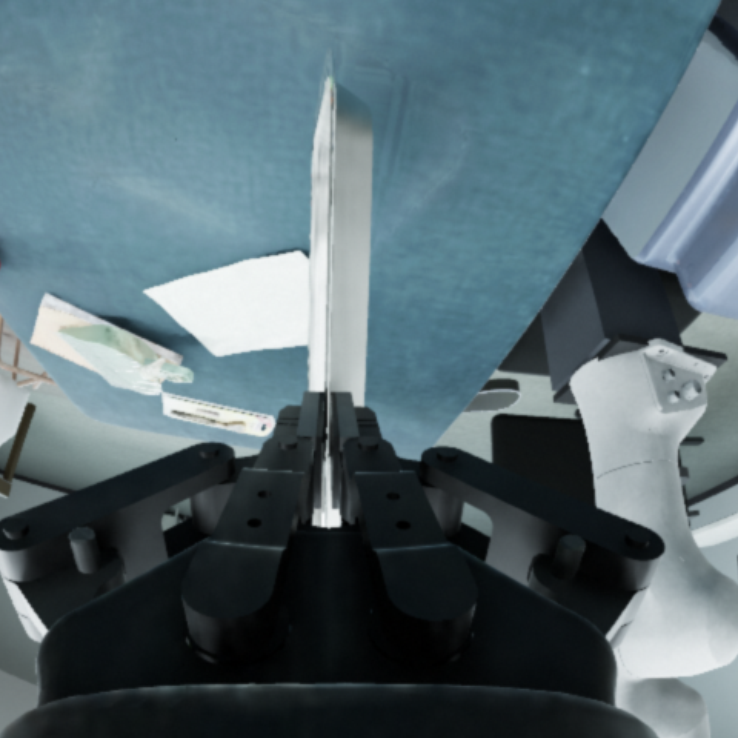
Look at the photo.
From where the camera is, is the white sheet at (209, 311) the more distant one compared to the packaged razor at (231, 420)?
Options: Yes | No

No

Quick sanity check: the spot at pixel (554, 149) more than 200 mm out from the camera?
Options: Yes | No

Yes

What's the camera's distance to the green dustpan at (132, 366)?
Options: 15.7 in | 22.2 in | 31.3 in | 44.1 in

22.2 in

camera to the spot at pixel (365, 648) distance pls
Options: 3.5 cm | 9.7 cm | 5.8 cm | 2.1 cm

5.8 cm

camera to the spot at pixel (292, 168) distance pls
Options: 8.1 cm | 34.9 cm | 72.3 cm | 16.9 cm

34.9 cm

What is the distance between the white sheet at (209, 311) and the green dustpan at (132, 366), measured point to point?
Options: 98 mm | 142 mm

142 mm

